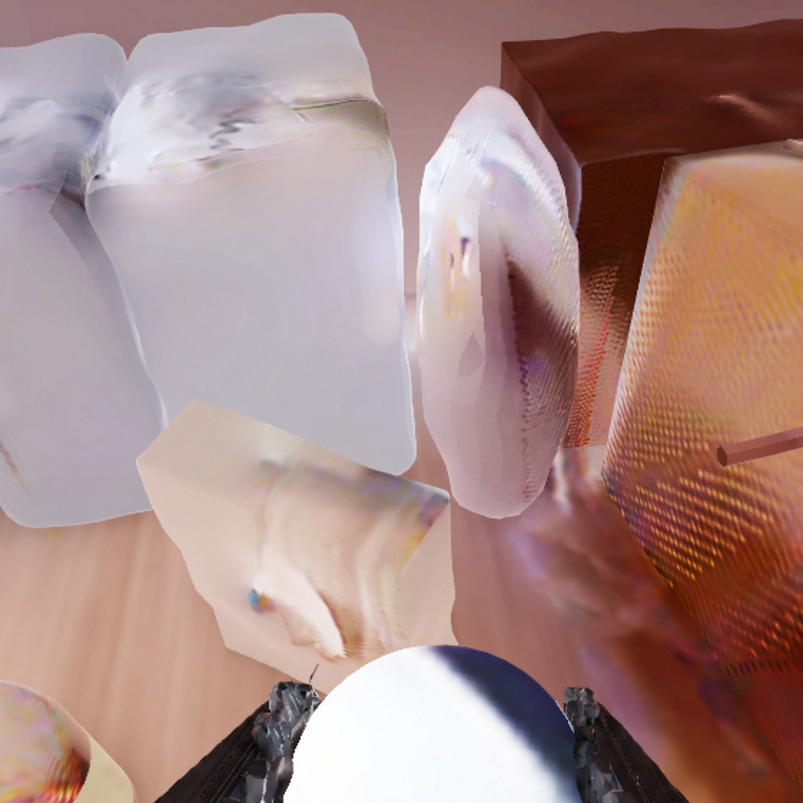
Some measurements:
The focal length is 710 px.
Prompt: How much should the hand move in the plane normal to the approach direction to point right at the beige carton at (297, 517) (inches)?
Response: Left 3.0 inches and down 3.7 inches

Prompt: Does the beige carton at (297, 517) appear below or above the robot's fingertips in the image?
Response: Above

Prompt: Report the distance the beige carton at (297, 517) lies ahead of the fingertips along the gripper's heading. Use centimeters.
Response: 21.6 centimeters

